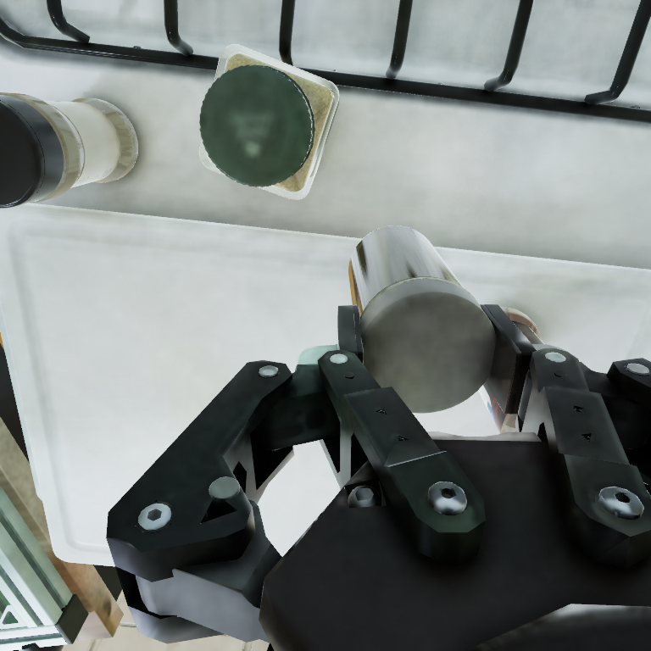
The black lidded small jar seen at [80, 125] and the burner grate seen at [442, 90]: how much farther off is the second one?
~1.5 inches.
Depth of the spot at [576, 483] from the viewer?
~3.0 inches.
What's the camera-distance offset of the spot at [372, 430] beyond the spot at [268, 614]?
~1.0 inches.
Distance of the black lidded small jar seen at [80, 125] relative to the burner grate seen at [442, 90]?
~7.6 inches.
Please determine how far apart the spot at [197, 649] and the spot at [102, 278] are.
~62.3 inches.
